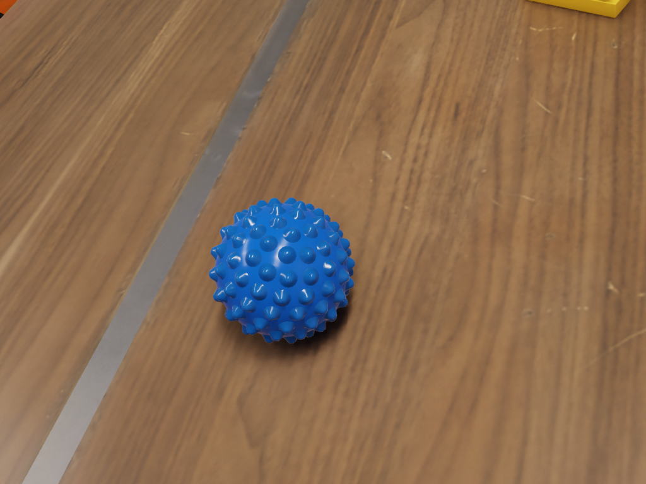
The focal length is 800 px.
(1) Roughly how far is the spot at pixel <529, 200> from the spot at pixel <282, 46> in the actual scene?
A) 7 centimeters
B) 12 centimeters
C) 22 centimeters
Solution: C
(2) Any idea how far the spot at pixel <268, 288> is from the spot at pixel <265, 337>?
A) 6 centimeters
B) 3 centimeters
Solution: B
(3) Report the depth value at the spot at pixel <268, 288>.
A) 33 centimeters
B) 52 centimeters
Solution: A
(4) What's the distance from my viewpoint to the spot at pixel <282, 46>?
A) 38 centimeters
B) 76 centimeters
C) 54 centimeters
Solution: C
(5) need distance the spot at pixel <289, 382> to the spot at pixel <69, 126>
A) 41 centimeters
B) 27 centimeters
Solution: B
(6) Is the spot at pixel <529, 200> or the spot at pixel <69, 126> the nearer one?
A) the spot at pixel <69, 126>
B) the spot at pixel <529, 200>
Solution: B
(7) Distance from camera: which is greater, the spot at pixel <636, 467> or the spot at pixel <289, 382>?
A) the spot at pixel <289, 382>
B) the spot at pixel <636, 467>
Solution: A
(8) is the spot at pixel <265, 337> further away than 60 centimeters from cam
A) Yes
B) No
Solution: B
